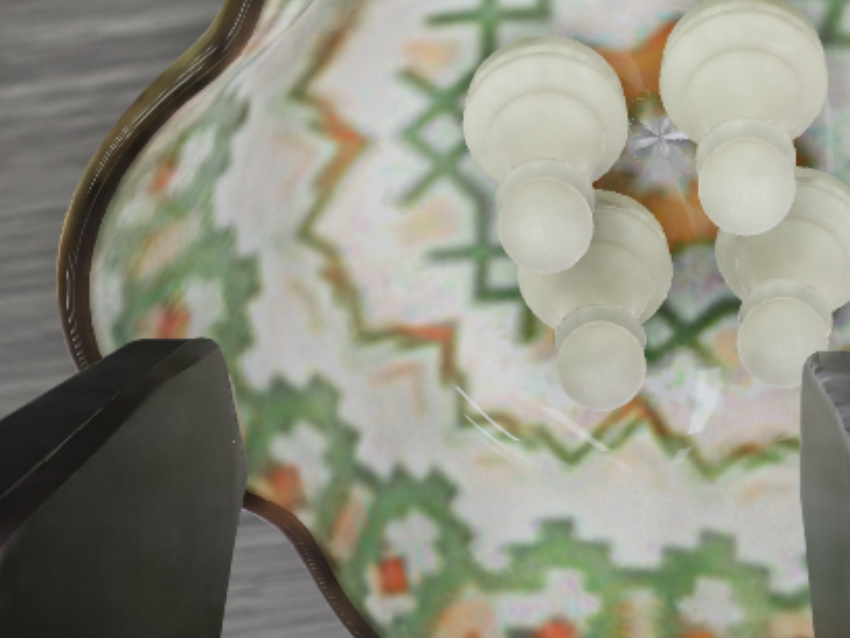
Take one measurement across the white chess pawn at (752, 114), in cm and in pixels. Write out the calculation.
Real size ≈ 1.5 cm
Opposite edges: (659, 85), (804, 130)
Size in pixels = √((804 - 659)² + (130 - 85)²) = 152 px
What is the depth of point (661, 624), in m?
0.17
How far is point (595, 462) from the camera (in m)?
0.18
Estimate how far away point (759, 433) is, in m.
0.18
